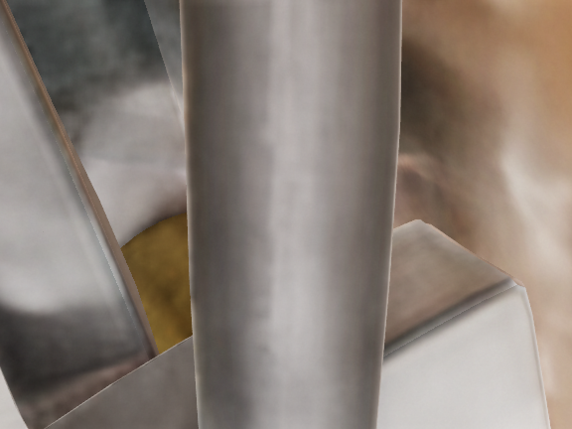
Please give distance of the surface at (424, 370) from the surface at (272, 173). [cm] 7.9cm.
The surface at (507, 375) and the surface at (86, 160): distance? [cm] 51.5cm.
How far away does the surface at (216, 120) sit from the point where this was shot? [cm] 10.0cm.
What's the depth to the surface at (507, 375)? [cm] 17.1cm.
